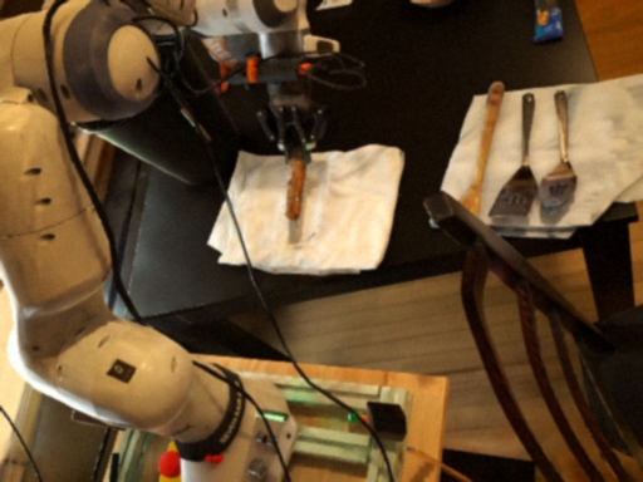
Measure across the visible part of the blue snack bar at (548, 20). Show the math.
Real size ≈ 4.7 cm
Edges: (534, 20), (561, 20)
Size in the image = 561 - 534 = 27 px
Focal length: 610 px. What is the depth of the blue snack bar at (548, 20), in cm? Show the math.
Depth = focal length × real size / size in the image = 610 × 4.7 / 27 = 106.2 cm
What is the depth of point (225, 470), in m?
0.842
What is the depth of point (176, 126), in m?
1.128
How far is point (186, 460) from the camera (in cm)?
83.2
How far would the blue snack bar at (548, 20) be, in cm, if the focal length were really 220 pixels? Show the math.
Depth = focal length × real size / size in the image = 220 × 4.7 / 27 = 38.3 cm
